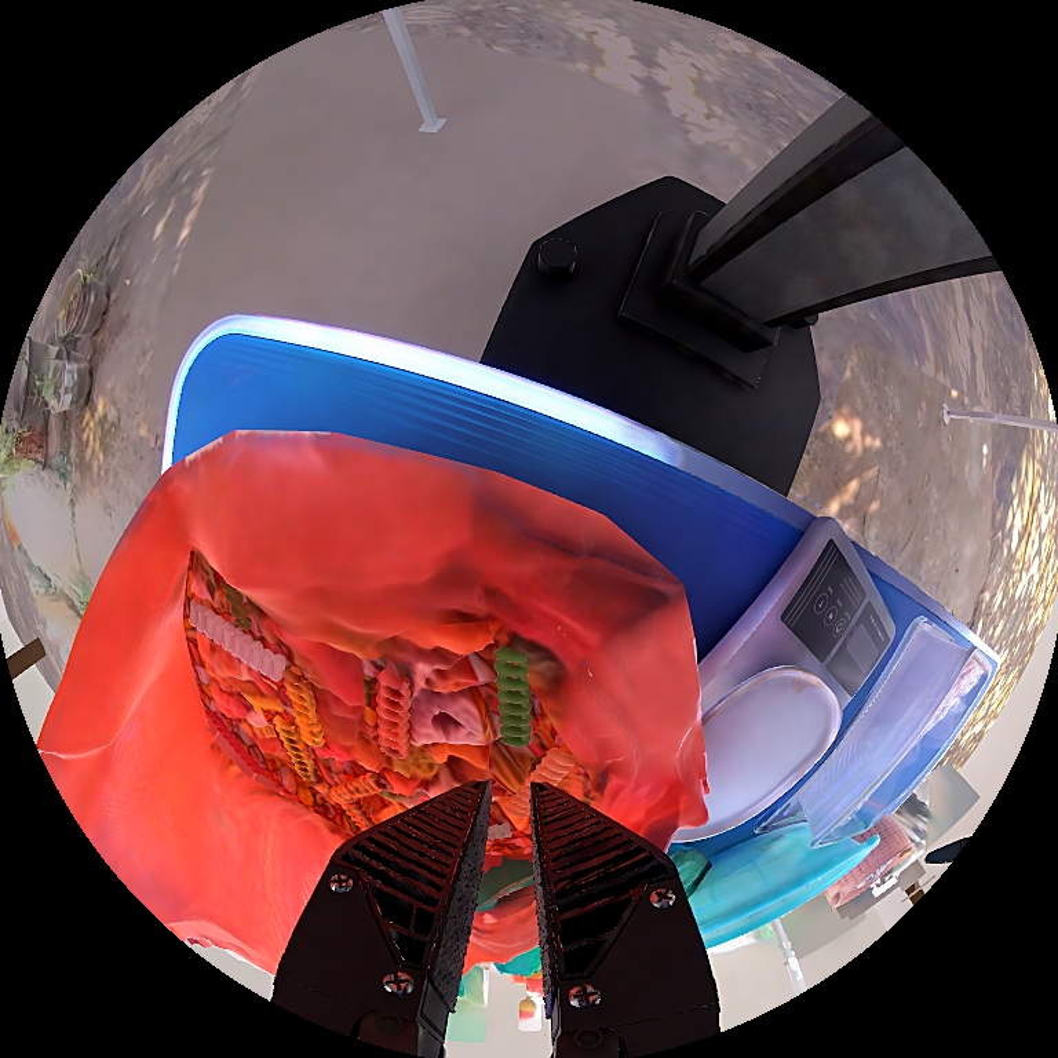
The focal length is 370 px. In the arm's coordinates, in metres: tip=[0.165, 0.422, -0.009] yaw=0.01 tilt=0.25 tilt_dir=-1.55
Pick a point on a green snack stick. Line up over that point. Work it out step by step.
Green snack stick: at (515, 722)
Where the gripper would land: (514, 709)
Error right in the image: about 0.001 m
Error up in the image: about -0.007 m
Image right, in the arm's axes = (cos(yaw), sin(yaw)) = (cos(0.01), sin(0.01)) = (1.000, 0.010)
Image up, in the arm's axes = (-sin(yaw), cos(yaw)) = (-0.010, 1.000)
Move = error right * image right + error up * image up = 0.001 * (1.000, 0.010) + (-0.007) * (-0.010, 1.000) = (0.001, -0.007) m
Goal = tip + move = (0.165, 0.422) + (0.001, -0.007) = (0.166, 0.415) m
Distance to move = sqrt(0.001^2 + (-0.007)^2) = 0.007 m
Lined up already (within 0.02 m)? 0.007 < 0.02, so yes
